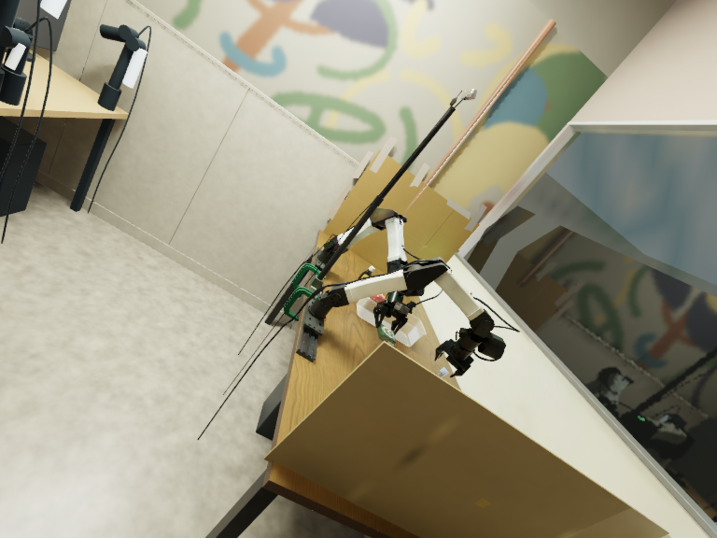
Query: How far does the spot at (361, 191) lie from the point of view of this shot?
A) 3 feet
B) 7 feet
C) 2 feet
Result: B
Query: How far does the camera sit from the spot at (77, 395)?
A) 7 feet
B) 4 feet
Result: B
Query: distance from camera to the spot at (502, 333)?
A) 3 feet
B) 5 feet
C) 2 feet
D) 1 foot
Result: B
